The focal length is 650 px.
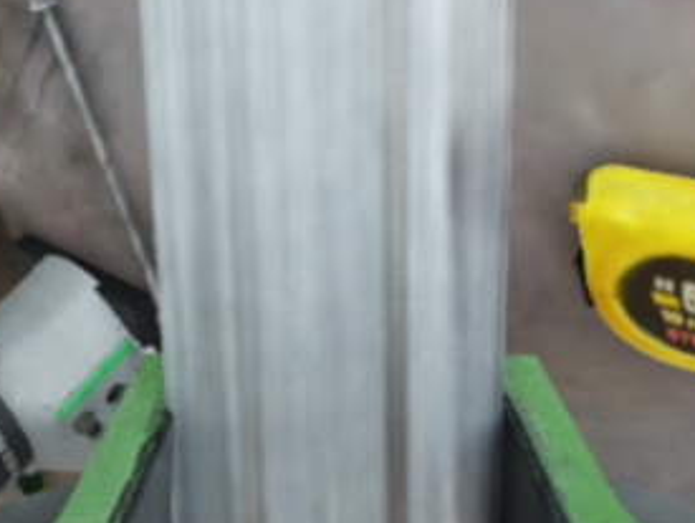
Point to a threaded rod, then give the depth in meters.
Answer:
[41, 6], 0.372 meters

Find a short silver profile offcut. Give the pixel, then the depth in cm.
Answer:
(360, 74), 7.8 cm

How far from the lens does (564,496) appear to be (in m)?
0.080

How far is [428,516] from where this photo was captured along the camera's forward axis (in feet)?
0.331

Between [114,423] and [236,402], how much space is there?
0.016m

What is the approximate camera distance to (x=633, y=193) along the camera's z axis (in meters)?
0.233

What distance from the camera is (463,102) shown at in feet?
0.261

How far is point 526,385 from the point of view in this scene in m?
0.101

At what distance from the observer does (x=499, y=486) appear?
0.100m

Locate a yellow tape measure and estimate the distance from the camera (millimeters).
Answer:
(655, 276), 235 millimeters

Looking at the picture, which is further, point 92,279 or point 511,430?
point 92,279

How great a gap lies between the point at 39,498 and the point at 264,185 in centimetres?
4.5

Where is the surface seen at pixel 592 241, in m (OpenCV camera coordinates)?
(0.087, -0.010, 0.240)

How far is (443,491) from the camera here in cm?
10.0

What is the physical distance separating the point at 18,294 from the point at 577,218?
1.576 feet

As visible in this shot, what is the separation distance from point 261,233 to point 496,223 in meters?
0.030

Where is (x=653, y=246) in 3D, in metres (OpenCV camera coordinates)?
(0.103, -0.008, 0.227)

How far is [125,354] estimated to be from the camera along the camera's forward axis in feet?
1.851

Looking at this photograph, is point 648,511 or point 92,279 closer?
point 648,511
